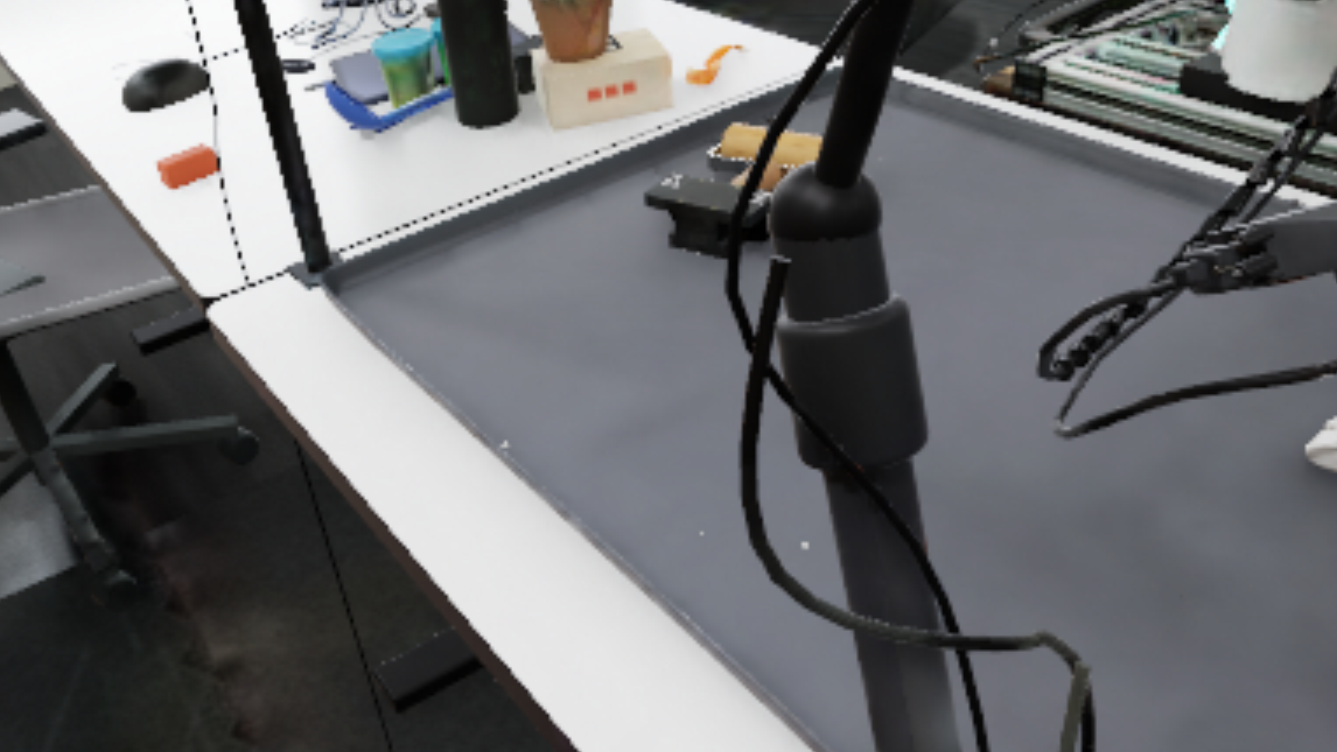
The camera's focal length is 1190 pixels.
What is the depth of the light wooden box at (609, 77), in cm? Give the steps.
Real span ≈ 14.6 cm
Endpoints: (535, 92), (671, 65)
Span in the image = √((671 − 535)² + (92 − 65)²) = 139 px
Distance = focal length × real span ÷ span in the image = 1190 × 14.6 ÷ 139 = 125.0 cm
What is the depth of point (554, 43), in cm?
124.8
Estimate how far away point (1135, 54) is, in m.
1.216
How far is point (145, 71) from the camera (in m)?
1.503
